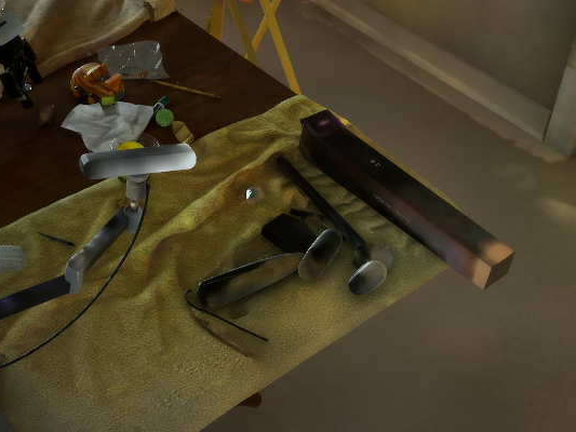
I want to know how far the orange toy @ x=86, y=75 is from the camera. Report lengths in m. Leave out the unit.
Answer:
2.79
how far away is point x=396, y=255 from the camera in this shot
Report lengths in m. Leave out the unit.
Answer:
2.53
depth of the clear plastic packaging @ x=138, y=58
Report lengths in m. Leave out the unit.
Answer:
2.92
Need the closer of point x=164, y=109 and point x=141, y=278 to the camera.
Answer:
point x=141, y=278
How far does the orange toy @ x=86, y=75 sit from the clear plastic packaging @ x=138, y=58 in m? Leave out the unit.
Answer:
0.17
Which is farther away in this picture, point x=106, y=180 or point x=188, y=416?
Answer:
point x=106, y=180
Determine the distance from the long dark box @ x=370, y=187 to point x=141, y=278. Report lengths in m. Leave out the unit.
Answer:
0.54
